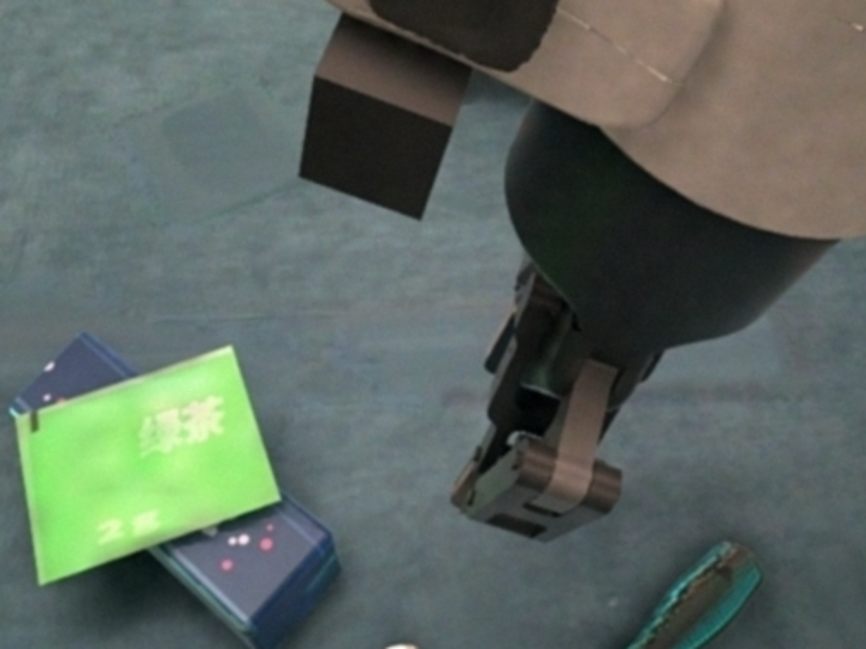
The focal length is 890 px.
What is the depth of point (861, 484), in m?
0.400
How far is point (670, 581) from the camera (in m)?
0.381
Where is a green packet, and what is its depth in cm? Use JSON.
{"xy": [131, 496], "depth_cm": 35.9}
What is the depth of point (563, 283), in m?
0.198
